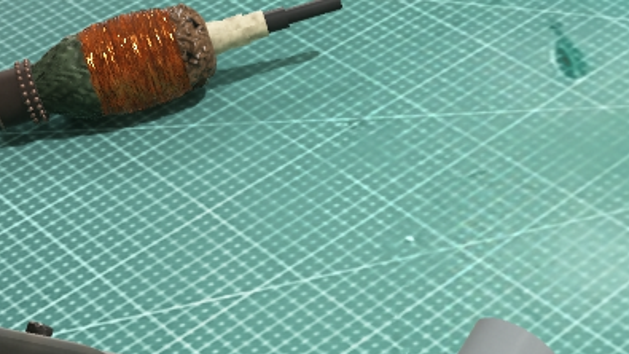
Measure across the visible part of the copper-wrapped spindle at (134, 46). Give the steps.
Physical size ≈ 3.8 cm
Opposite edges: (124, 14), (155, 106)
Size in the image = √((155 − 124)² + (106 − 14)²) = 97 px
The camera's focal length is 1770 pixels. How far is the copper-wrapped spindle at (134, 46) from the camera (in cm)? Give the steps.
Depth = focal length × physical size / size in the image = 1770 × 3.8 / 97 = 69.3 cm
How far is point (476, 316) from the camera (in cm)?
60.7
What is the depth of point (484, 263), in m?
0.627
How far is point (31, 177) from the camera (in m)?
0.691
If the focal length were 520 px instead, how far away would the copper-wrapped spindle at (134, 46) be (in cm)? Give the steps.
Depth = focal length × physical size / size in the image = 520 × 3.8 / 97 = 20.4 cm
